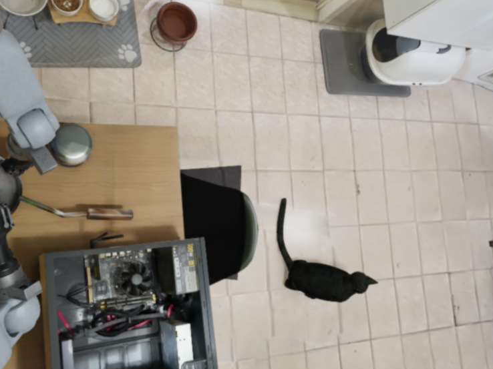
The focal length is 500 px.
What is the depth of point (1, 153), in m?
1.382
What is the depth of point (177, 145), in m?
1.603
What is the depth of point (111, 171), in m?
1.500
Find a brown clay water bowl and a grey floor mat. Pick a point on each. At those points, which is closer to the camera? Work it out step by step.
Brown clay water bowl: at (170, 25), depth ≈ 238.4 cm
Grey floor mat: at (332, 87), depth ≈ 286.7 cm
Compare the depths: 238.4 < 286.7
Closer to the camera: brown clay water bowl
